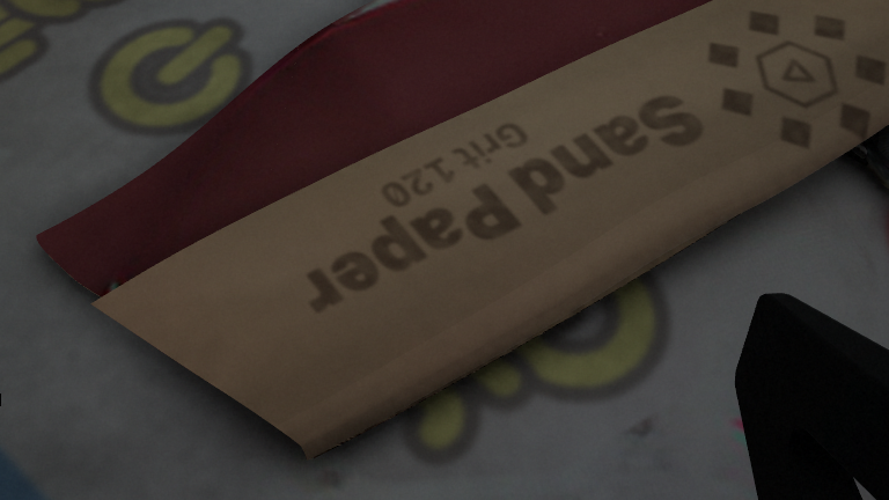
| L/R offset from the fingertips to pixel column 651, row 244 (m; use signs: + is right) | 0.06 |
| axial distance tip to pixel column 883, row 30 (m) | 0.13 |
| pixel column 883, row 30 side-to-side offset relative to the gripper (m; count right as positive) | 0.12 |
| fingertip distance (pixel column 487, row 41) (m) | 0.17 |
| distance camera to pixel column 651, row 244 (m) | 0.18 |
